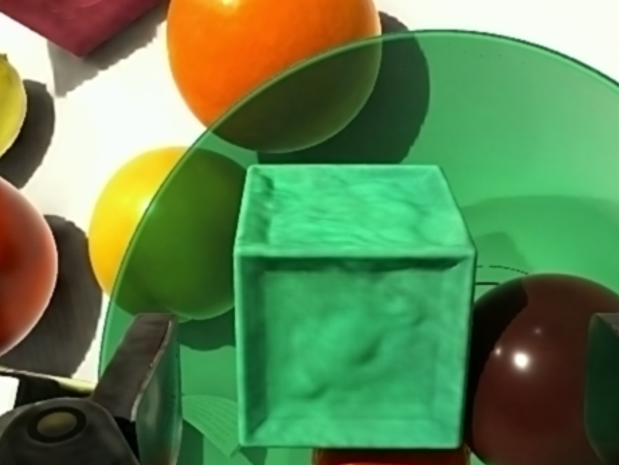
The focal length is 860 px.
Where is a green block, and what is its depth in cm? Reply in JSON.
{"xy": [357, 375], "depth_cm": 20.2}
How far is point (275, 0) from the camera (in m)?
0.25
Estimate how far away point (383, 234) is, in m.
0.20
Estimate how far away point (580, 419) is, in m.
0.19
